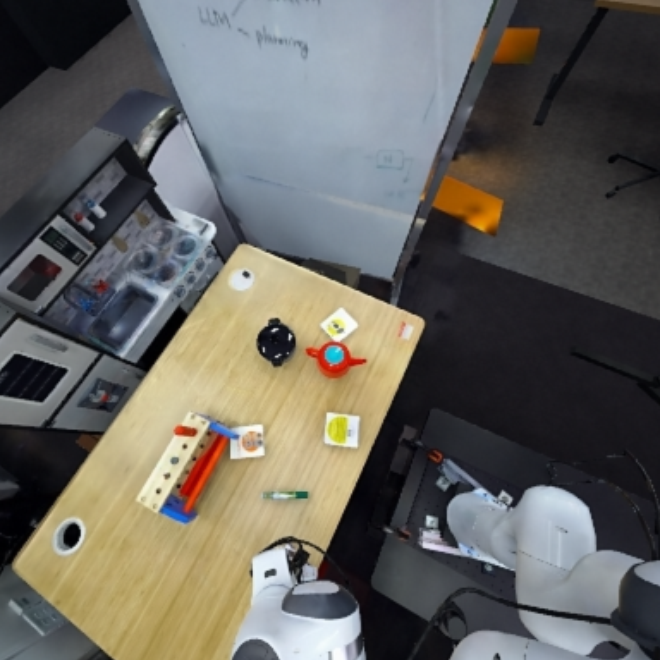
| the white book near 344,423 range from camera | 85.1 centimeters |
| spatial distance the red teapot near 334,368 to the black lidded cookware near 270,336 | 22.4 centimeters |
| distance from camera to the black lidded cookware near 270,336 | 89.2 centimeters |
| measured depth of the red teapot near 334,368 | 84.8 centimeters |
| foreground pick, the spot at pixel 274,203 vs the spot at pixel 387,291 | The spot at pixel 274,203 |
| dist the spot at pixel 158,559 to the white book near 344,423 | 62.8 centimeters |
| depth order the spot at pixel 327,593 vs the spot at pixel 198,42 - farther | The spot at pixel 198,42 |
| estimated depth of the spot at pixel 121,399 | 107.2 centimeters |
